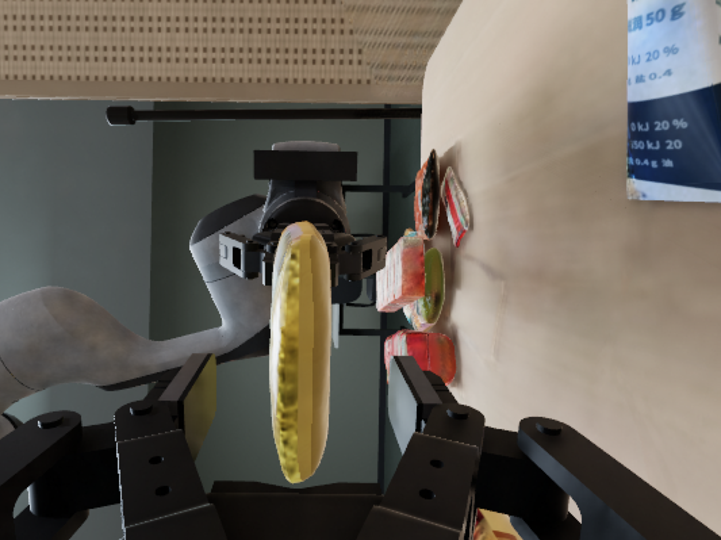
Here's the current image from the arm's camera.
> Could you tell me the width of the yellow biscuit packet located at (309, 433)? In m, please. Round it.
0.02 m
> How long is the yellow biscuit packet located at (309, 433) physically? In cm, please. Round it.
10 cm
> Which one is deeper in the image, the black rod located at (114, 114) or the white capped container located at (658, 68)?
the black rod
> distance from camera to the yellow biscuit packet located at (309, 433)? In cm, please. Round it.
16 cm
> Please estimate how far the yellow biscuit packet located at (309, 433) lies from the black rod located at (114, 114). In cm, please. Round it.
91 cm
